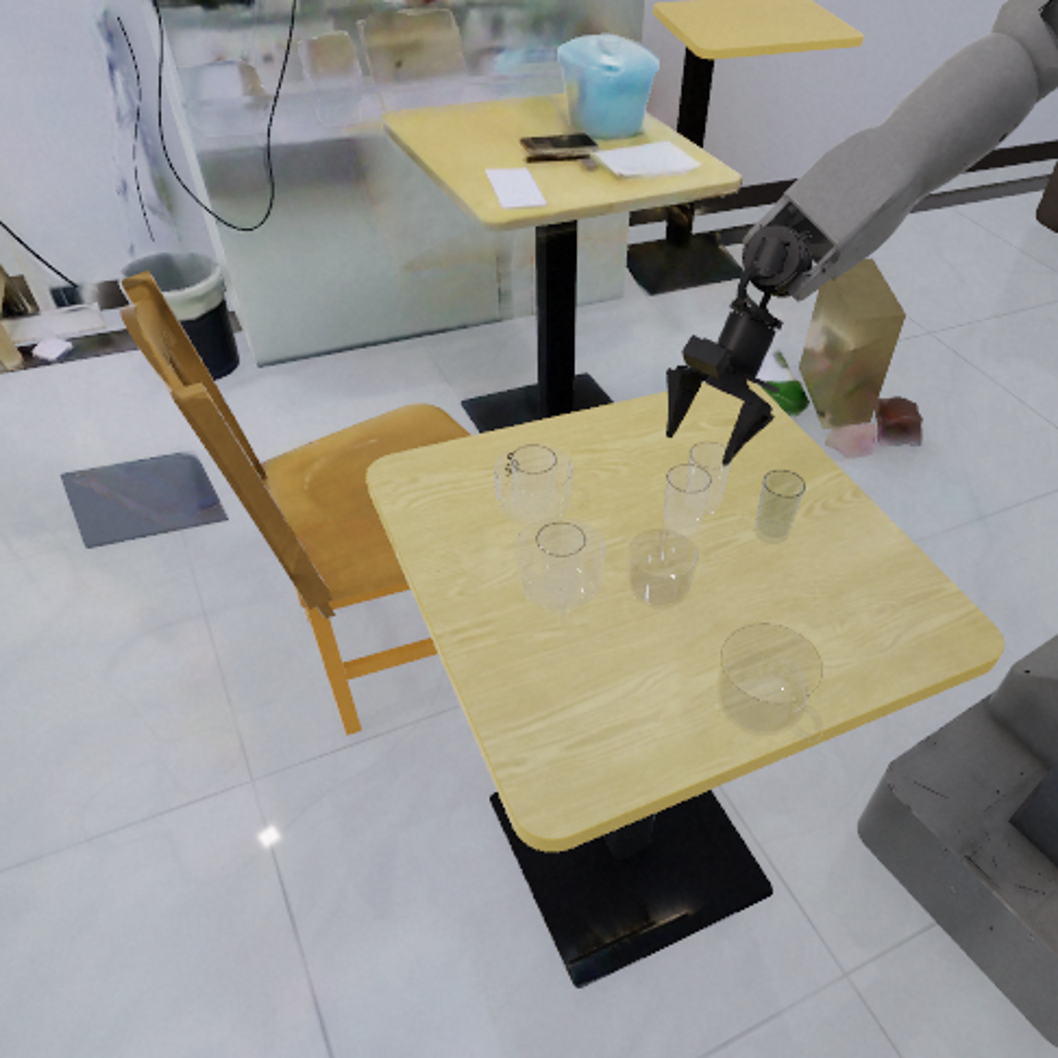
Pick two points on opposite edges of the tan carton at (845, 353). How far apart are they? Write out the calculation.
Actual span ≈ 48.3 cm
Edges: (821, 426), (875, 263)
Apparent span = √((875 - 821)² + (426 - 263)²) = 172 px
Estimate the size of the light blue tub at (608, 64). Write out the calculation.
Actual span ≈ 18.9 cm
Edges: (564, 87), (650, 87)
Apparent span = 650 - 564 = 86 px
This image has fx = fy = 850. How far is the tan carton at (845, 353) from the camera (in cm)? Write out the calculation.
Distance from the camera = focal length × actual span / apparent span = 850 × 48.3 / 172 = 238.7 cm
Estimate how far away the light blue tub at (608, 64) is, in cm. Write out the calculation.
Distance from the camera = focal length × actual span / apparent span = 850 × 18.9 / 86 = 186.8 cm
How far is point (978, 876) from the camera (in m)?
1.353
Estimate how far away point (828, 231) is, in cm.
89.6
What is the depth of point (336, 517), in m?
1.530
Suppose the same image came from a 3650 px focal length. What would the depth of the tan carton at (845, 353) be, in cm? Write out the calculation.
Distance from the camera = focal length × actual span / apparent span = 3650 × 48.3 / 172 = 1025.0 cm
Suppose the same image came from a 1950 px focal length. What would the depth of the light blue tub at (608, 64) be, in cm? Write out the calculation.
Distance from the camera = focal length × actual span / apparent span = 1950 × 18.9 / 86 = 428.5 cm
